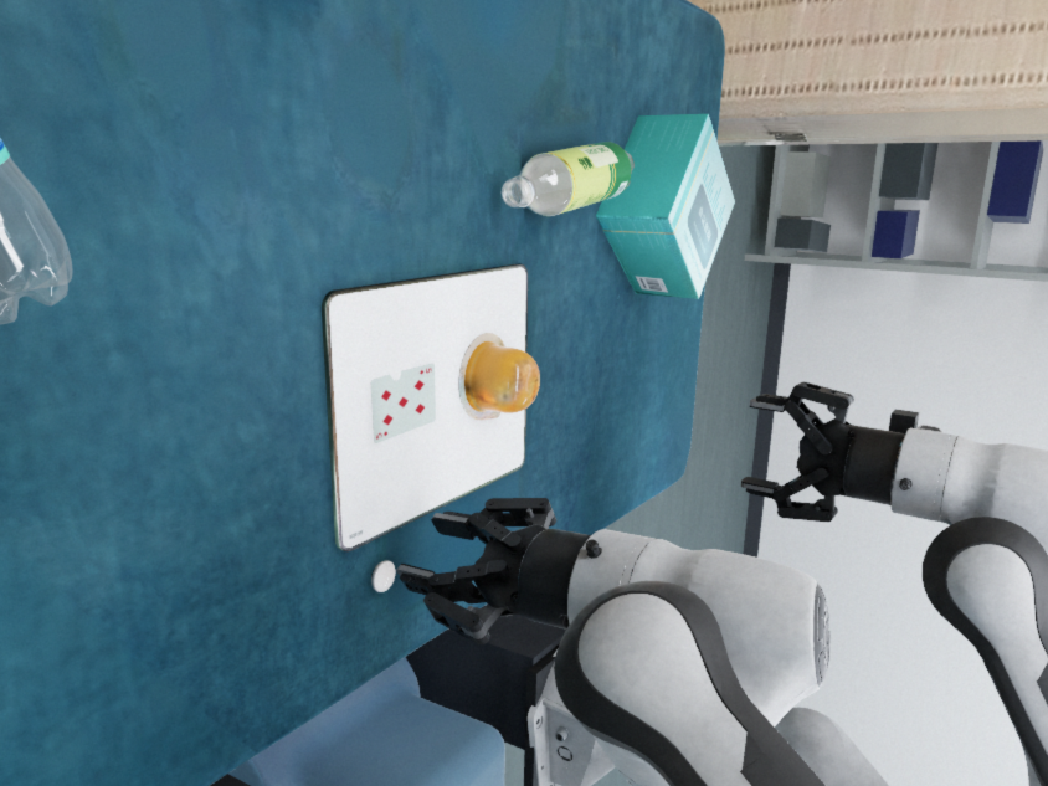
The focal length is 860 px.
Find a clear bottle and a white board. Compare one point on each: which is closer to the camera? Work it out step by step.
Clear bottle: pixel (534, 189), depth ~ 81.9 cm
White board: pixel (354, 347), depth ~ 70.0 cm
Depths: 70.0 < 81.9
Closer to the camera: white board
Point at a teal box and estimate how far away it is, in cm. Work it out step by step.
Pixel: (679, 250)
Edges: (634, 292), (700, 114)
Size in the image = sqrt((700 - 634)**2 + (292 - 114)**2) = 190 px
True size ~ 23.2 cm
Depth = focal length * true size / size in the image = 860 * 23.2 / 190 = 105.0 cm
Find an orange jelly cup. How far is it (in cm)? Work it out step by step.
Pixel: (498, 379)
Edges: (459, 376), (539, 376)
Size in the image = 539 - 459 = 80 px
True size ~ 7.9 cm
Depth = focal length * true size / size in the image = 860 * 7.9 / 80 = 84.9 cm
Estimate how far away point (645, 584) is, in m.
0.512
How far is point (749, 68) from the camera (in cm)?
131.4
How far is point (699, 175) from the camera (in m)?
1.034
